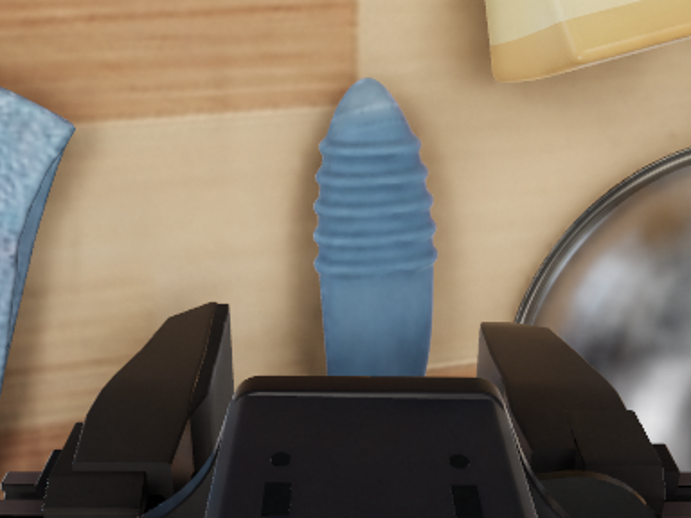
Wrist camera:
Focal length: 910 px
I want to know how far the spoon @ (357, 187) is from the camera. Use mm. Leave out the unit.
158
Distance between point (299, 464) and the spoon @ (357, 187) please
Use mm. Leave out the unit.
85
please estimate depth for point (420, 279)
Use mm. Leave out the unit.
166
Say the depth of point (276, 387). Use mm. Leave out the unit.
90
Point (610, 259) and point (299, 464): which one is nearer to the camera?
point (299, 464)
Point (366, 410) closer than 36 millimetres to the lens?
Nope.
